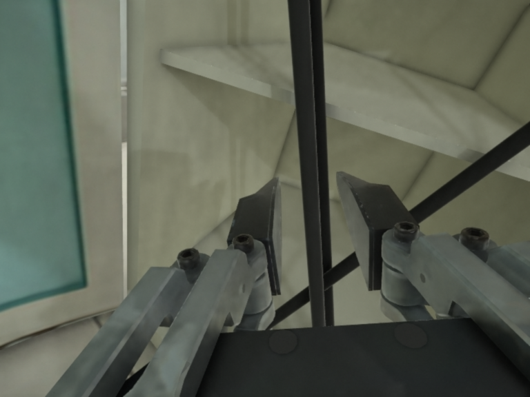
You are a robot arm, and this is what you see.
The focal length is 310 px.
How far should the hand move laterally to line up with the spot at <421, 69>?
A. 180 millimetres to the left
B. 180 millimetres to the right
B.
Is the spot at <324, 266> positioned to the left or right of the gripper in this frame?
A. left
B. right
B.
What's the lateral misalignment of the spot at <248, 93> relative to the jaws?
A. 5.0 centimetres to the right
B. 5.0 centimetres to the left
B.
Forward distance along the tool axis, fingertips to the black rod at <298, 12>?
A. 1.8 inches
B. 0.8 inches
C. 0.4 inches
A.
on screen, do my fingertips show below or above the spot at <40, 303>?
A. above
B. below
A.
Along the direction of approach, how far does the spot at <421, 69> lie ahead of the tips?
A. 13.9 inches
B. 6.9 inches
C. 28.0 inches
A.
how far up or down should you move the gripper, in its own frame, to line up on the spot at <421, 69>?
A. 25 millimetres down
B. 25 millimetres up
B.
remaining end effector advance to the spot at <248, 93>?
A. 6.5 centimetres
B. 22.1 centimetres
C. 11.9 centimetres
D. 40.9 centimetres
B.
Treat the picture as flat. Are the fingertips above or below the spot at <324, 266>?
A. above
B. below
A.
